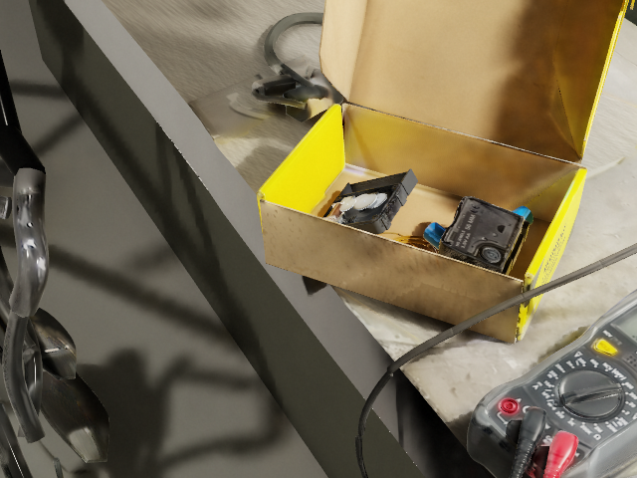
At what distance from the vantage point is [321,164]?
0.72 m

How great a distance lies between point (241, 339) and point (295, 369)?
0.18m

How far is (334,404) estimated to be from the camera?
110.0cm

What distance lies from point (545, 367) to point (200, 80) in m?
0.42

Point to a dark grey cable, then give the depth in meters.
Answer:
(462,327), 0.600 meters

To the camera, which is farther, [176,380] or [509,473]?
[176,380]

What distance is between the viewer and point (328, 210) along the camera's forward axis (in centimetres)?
71.0

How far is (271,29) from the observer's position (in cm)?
89.7

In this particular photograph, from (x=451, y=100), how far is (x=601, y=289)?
16.0 cm

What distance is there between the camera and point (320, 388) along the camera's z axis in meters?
1.12

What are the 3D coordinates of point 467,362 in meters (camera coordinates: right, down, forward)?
(0.089, 0.074, 0.623)

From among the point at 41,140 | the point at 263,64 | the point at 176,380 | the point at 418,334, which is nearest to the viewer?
the point at 418,334

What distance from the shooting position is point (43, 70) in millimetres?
1886

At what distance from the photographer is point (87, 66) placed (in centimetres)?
159.5

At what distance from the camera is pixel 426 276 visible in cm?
62.8

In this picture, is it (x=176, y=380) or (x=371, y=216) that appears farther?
(x=176, y=380)

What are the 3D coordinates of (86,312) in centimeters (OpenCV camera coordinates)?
(-32.0, 10.1, 142.8)

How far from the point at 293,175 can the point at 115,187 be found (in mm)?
990
